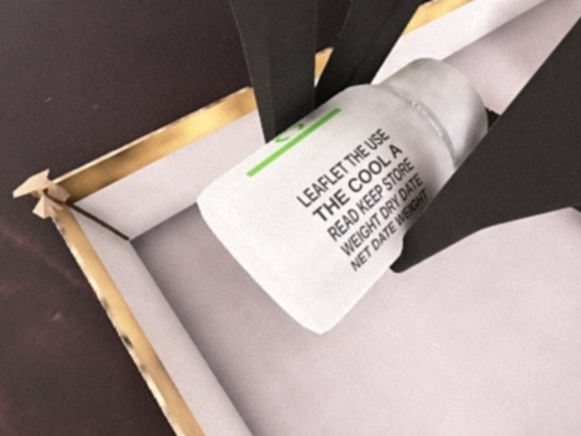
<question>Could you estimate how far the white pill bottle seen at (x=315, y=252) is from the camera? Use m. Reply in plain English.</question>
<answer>The estimated depth of the white pill bottle seen at (x=315, y=252) from the camera is 0.059 m.</answer>
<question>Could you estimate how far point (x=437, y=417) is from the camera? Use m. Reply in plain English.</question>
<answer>The estimated depth of point (x=437, y=417) from the camera is 0.112 m.</answer>
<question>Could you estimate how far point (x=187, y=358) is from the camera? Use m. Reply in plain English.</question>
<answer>The estimated depth of point (x=187, y=358) from the camera is 0.115 m.</answer>
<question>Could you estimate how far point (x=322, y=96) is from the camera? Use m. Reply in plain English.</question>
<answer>The estimated depth of point (x=322, y=96) from the camera is 0.082 m.</answer>
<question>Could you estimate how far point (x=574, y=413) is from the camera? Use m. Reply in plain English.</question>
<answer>The estimated depth of point (x=574, y=413) from the camera is 0.106 m.</answer>
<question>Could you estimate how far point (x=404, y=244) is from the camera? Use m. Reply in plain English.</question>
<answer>The estimated depth of point (x=404, y=244) from the camera is 0.068 m.</answer>
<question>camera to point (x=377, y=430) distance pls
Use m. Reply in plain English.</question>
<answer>Point (x=377, y=430) is at a depth of 0.113 m.</answer>
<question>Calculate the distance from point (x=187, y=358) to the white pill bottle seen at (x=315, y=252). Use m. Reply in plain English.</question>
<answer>Going straight from point (x=187, y=358) to the white pill bottle seen at (x=315, y=252) covers 0.070 m.</answer>
